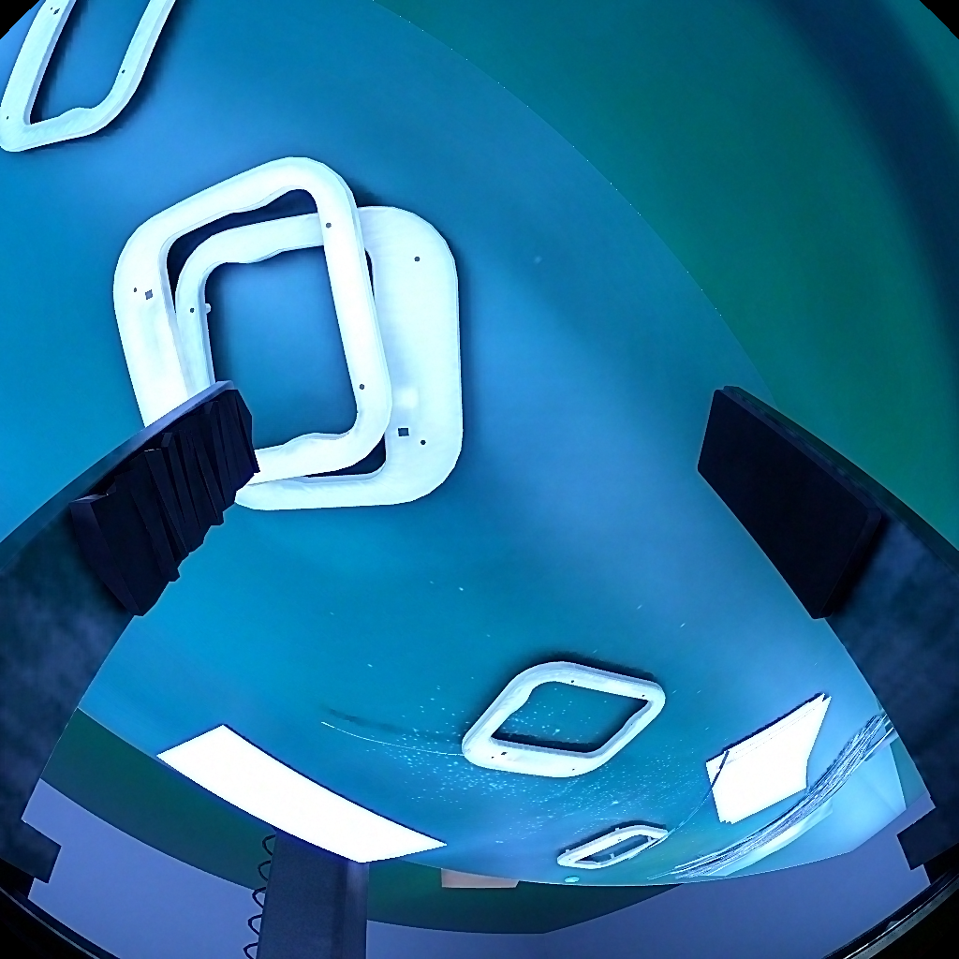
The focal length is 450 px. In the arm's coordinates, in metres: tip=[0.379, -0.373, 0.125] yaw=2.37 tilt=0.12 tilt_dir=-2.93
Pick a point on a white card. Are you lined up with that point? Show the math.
White card: at (220, 772)
Where the gripper would land: (465, 371)
Gap right in the picture ≈ -0.169 m
Gap up in the picture ≈ -0.248 m
Picture right, in the arm's axes = (cos(yaw), sin(yaw)) = (cos(2.37), sin(2.37)) = (-0.717, 0.697)
Picture up, in the arm's axes = (-sin(yaw), cos(yaw)) = (-0.697, -0.717)
Move = gap right · picture right + gap up · picture up = -0.169 · (-0.717, 0.697) + (-0.248) · (-0.697, -0.717) = (0.294, 0.060) m
Target = tip + move = (0.379, -0.373) + (0.294, 0.060) = (0.673, -0.313) m
Length of the move = √(0.294² + 0.060²) = 0.300 m
Lined up (within 0.02 m)? 0.300 ≥ 0.02, so no
